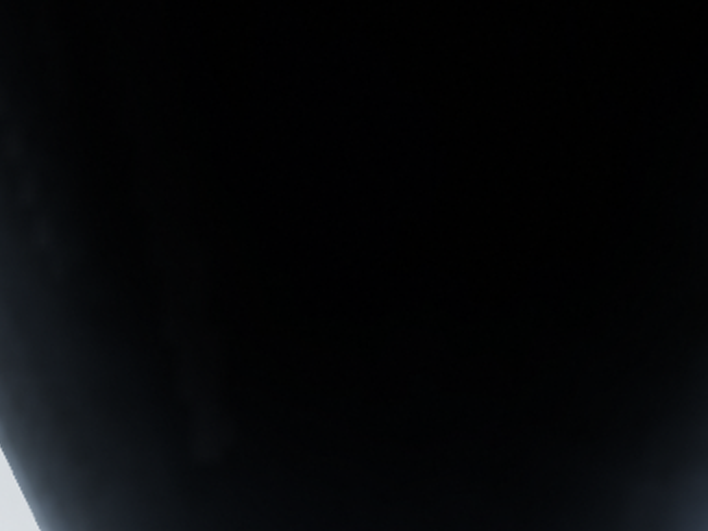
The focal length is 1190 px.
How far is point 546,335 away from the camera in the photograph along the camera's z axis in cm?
6.1

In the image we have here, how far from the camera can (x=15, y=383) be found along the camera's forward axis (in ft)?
0.249

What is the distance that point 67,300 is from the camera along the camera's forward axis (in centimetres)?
6.5

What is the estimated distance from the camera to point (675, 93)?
0.053 metres

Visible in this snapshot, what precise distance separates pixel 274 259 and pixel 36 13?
0.051ft

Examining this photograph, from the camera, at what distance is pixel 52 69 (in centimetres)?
5.4

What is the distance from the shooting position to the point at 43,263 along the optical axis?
6.4 cm

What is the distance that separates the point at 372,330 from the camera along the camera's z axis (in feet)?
0.198

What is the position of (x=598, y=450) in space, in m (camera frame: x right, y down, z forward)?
(0.014, 0.011, 0.069)

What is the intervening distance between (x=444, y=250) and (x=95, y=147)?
1.7 cm

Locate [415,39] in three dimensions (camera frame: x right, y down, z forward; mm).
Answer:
(3, -9, 49)

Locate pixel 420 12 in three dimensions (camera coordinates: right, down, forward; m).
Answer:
(0.003, -0.010, 0.048)

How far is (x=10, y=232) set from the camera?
0.210ft

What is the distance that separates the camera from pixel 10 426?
0.270 ft
